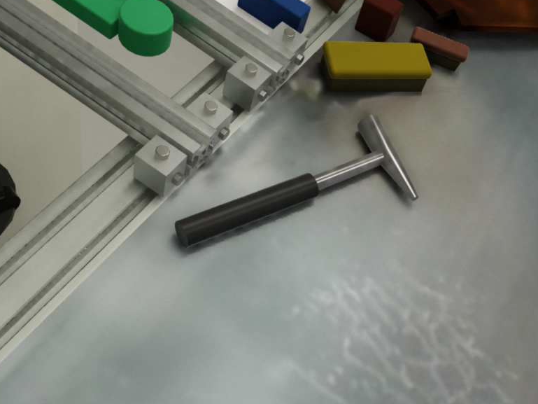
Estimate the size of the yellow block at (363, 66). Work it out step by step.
Real span ≈ 9.7 cm
Edges: (321, 66), (430, 66)
Span in pixels = 430 − 321 = 109 px
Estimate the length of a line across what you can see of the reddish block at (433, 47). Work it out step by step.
Real span ≈ 5.6 cm
Edges: (410, 39), (465, 60)
Span in pixels = √((465 − 410)² + (60 − 39)²) = 59 px
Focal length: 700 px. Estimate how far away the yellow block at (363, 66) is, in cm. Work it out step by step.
Distance from the camera = focal length × real span / span in pixels = 700 × 9.7 / 109 = 62.3 cm
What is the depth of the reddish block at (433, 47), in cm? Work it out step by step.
Distance from the camera = focal length × real span / span in pixels = 700 × 5.6 / 59 = 66.4 cm
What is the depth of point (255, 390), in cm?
45.4
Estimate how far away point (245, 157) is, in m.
0.548
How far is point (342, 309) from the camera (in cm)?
50.2
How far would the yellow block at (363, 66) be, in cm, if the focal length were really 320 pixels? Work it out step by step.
Distance from the camera = focal length × real span / span in pixels = 320 × 9.7 / 109 = 28.5 cm
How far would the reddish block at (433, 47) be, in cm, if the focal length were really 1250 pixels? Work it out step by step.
Distance from the camera = focal length × real span / span in pixels = 1250 × 5.6 / 59 = 118.6 cm
